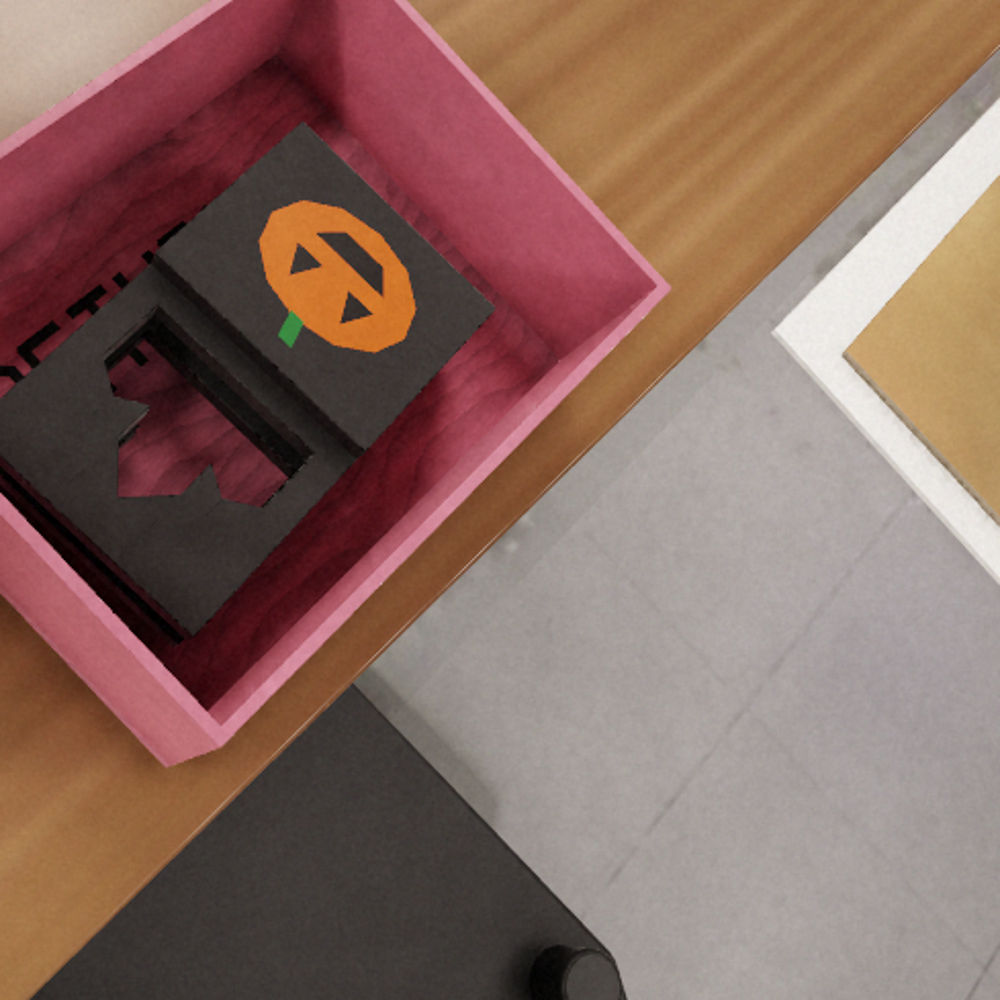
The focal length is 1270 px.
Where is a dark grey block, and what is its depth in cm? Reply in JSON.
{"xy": [324, 352], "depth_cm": 28.6}
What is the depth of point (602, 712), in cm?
134.4
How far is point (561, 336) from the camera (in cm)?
34.2
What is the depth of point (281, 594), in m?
0.306
